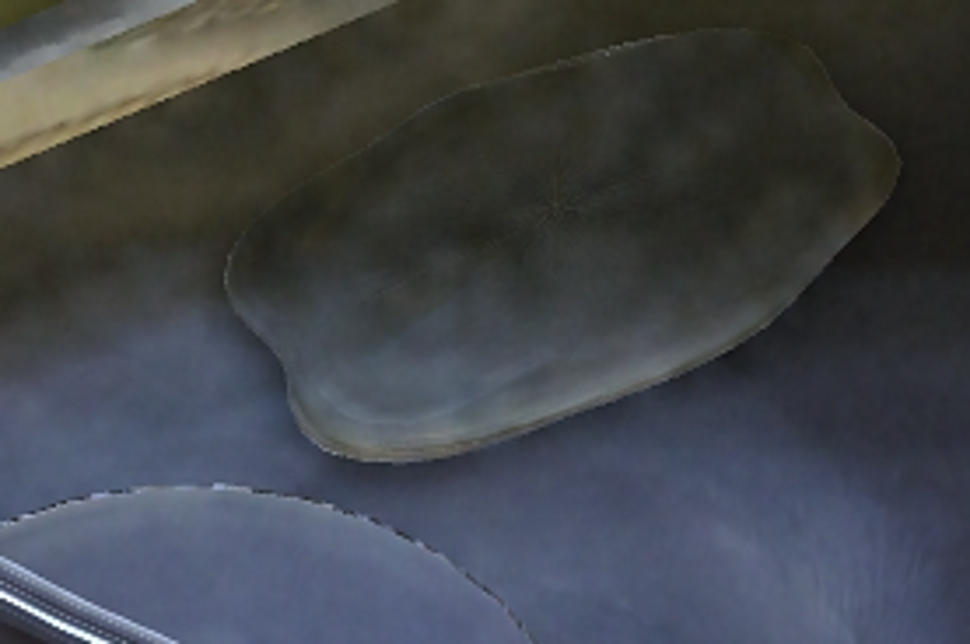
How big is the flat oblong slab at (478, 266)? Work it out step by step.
Actual span: about 12.5 cm
Edges: (266, 345), (867, 122)
Apparent span = sqrt((867 - 266)^2 + (345 - 122)^2) = 641 px
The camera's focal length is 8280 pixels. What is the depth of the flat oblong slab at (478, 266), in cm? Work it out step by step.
Depth = focal length * actual span / apparent span = 8280 * 12.5 / 641 = 161.5 cm
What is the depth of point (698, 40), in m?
1.59
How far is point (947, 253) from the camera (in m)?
1.58
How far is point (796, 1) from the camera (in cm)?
161.3
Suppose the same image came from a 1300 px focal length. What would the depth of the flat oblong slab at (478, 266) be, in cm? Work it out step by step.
Depth = focal length * actual span / apparent span = 1300 * 12.5 / 641 = 25.4 cm
